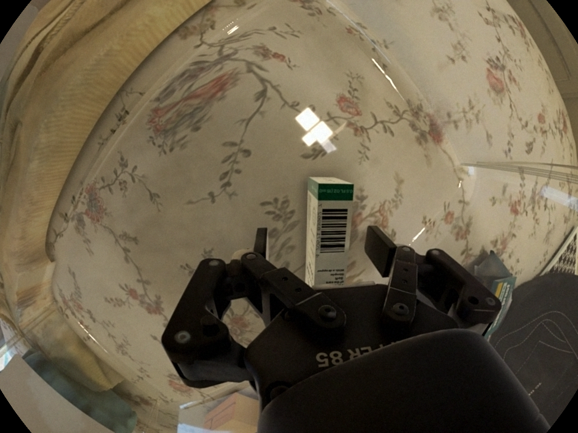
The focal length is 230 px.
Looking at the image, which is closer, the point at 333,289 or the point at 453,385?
the point at 453,385

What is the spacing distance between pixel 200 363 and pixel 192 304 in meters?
0.024

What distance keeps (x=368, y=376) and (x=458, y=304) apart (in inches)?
2.99

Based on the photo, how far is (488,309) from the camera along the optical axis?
6.7 centimetres

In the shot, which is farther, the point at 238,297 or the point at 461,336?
the point at 238,297

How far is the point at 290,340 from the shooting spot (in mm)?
68

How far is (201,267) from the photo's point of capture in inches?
4.07

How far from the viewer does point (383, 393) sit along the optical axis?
0.029 m

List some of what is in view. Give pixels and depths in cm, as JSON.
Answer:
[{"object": "small white box", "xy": [323, 224], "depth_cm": 13.8}]

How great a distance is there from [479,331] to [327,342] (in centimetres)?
7.6

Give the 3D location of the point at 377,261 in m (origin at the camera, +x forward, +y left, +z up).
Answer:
(0.144, -0.058, -0.030)

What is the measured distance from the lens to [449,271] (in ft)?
0.321

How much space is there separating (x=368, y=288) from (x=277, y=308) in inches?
1.61

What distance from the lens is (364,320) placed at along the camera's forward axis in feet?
0.251

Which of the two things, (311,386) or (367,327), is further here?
(367,327)

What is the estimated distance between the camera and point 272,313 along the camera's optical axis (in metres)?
0.096

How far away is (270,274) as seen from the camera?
0.093 meters

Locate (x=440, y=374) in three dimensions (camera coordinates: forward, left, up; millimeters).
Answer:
(28, -26, -28)
